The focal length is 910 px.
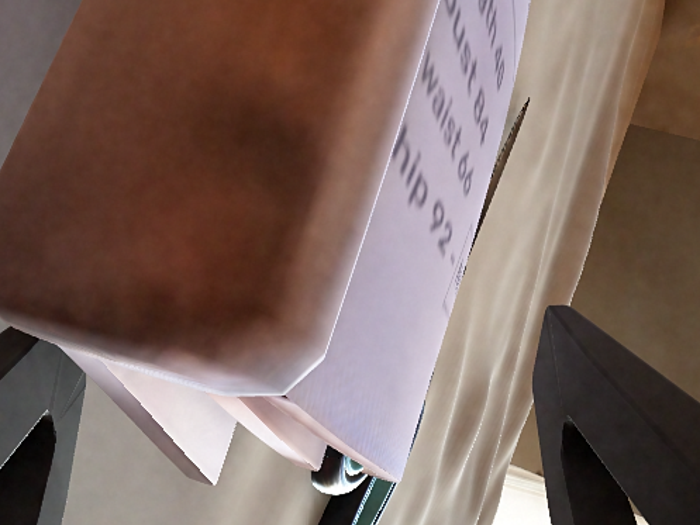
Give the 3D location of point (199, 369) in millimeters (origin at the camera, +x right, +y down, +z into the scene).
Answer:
(-13, 9, 76)

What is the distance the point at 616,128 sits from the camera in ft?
2.45

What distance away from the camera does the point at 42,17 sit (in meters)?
0.12

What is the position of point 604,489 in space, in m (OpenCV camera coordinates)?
(0.029, 0.026, 0.108)

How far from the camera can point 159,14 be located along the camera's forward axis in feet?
0.26

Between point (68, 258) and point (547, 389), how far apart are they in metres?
0.07

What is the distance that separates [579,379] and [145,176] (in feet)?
0.18

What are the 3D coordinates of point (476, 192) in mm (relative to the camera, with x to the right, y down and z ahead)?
(23, -13, 162)

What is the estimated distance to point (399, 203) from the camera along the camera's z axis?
0.12m

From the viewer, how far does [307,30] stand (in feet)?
0.26

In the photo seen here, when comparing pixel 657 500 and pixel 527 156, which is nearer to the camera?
pixel 657 500

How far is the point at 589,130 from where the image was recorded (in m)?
0.61

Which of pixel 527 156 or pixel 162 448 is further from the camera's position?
pixel 527 156

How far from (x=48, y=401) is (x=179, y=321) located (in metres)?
0.04

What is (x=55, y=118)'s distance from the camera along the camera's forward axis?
78 mm

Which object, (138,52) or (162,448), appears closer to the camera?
(138,52)

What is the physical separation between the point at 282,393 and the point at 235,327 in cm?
1.2

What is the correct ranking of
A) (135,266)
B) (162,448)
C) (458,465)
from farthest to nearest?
(458,465) → (162,448) → (135,266)

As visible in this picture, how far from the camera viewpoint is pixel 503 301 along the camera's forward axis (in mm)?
500

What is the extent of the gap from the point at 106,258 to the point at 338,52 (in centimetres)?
2.8

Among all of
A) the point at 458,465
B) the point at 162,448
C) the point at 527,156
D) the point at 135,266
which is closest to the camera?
the point at 135,266

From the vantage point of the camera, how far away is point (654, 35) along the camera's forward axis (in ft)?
2.63

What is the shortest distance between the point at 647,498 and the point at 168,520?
5.47 inches
